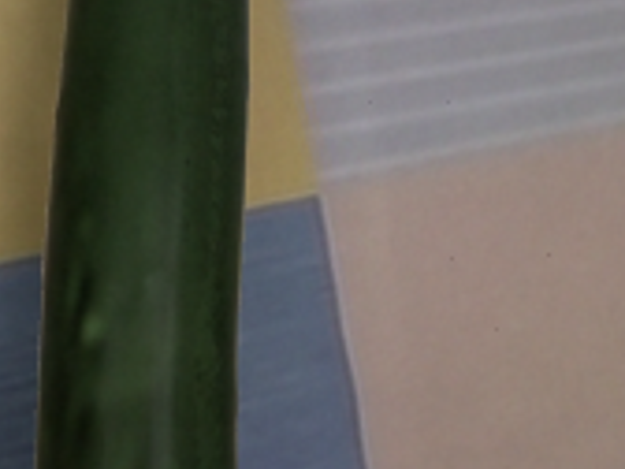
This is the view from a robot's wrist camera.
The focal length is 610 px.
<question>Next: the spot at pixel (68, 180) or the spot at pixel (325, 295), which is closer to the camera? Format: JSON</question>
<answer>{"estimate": "spot at pixel (68, 180)"}</answer>
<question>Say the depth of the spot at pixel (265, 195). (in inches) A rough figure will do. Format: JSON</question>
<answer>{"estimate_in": 7}</answer>
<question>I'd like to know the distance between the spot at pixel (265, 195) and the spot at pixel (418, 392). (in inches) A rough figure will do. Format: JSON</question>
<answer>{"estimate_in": 3}</answer>
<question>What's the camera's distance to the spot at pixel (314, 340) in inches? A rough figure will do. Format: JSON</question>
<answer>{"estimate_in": 8}</answer>
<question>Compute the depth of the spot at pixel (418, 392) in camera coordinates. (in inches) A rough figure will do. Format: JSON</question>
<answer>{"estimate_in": 8}</answer>
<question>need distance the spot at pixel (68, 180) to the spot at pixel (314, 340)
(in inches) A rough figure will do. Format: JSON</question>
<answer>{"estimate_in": 5}</answer>
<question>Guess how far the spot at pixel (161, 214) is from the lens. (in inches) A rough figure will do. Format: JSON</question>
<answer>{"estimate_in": 3}</answer>
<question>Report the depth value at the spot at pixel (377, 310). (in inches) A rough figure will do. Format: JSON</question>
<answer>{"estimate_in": 8}</answer>
